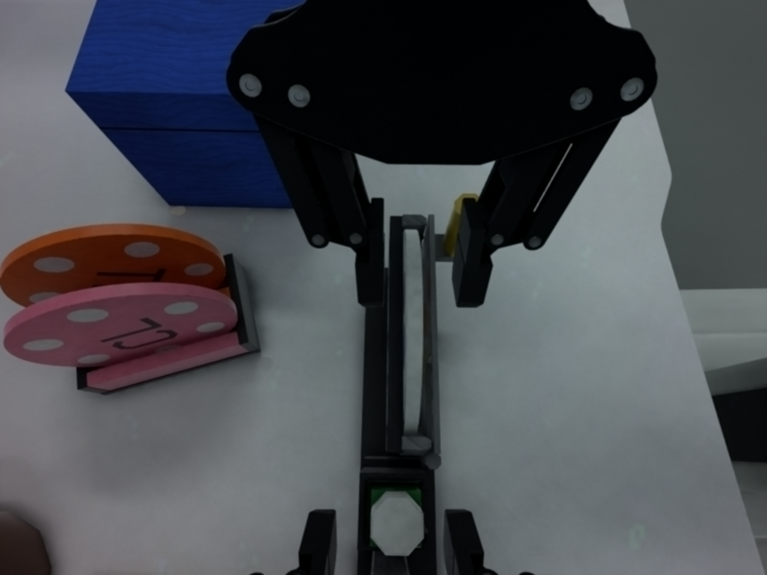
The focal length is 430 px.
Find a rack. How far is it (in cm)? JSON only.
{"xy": [229, 350], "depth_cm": 26.0}
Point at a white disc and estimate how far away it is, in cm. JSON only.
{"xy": [414, 330], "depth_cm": 16.8}
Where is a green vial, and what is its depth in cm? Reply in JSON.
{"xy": [399, 520], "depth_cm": 15.4}
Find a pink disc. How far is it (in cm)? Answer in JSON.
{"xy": [108, 311], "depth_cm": 19.2}
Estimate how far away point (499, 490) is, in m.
0.254
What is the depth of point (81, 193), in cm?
32.2
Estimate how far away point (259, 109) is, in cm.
9.3
